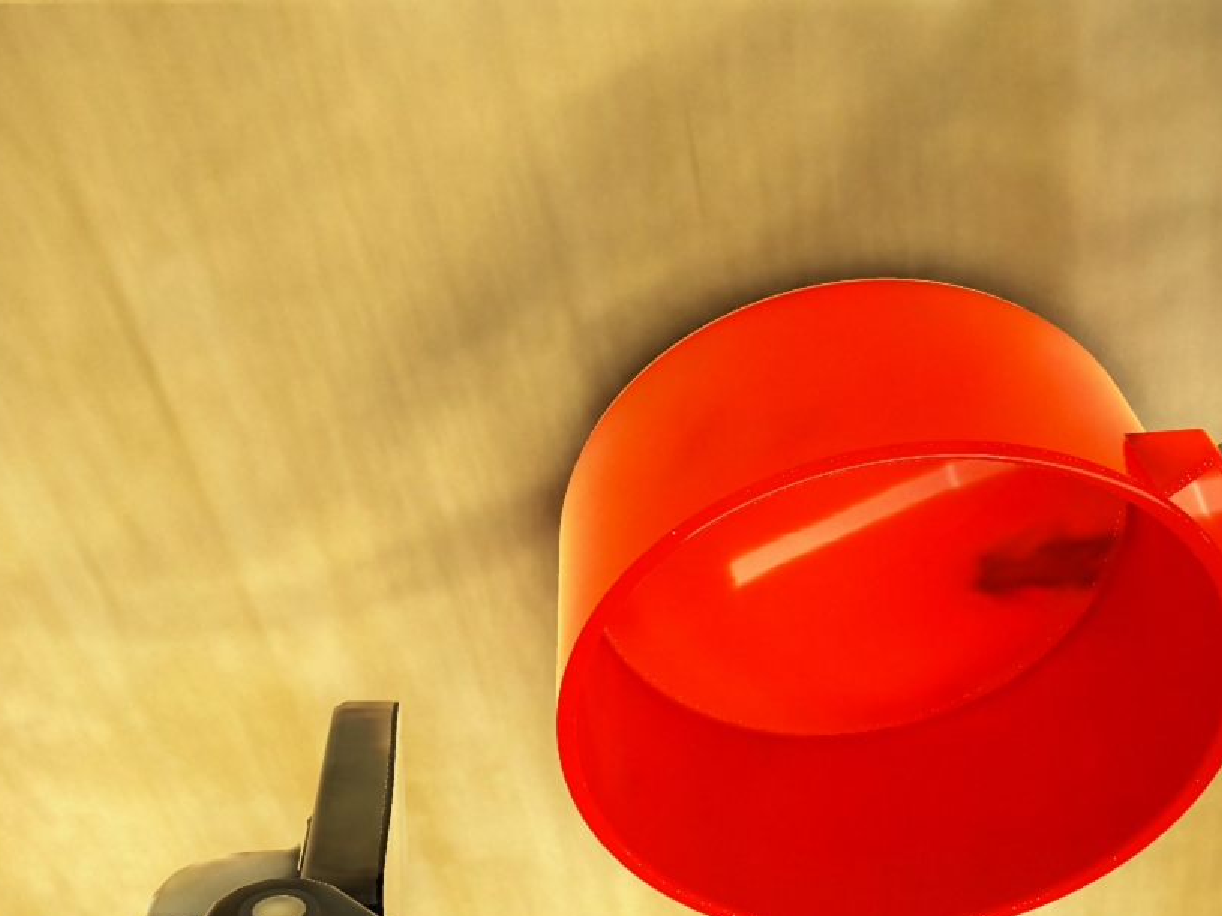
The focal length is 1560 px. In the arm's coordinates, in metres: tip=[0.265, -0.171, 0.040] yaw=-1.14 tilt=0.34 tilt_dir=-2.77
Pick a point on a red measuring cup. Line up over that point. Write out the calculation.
Red measuring cup: pixel (988, 627)
Going straight down, the gripper lands at: (776, 569)
Error right in the picture ≈ 0.028 m
Error up in the picture ≈ -0.009 m
Picture right, in the arm's axes = (cos(yaw), sin(yaw)) = (cos(-1.14), sin(-1.14)) = (0.418, -0.909)
Picture up, in the arm's axes = (-sin(yaw), cos(yaw)) = (0.909, 0.418)
Move = error right * picture right + error up * picture up = 0.028 * (0.418, -0.909) + (-0.009) * (0.909, 0.418) = (0.004, -0.029) m
Goal = tip + move = (0.265, -0.171) + (0.004, -0.029) = (0.269, -0.200) m
Distance to move = sqrt(0.004^2 + (-0.029)^2) = 0.029 m
Already lined up (within 0.02 m)? 0.029 >= 0.02, so no
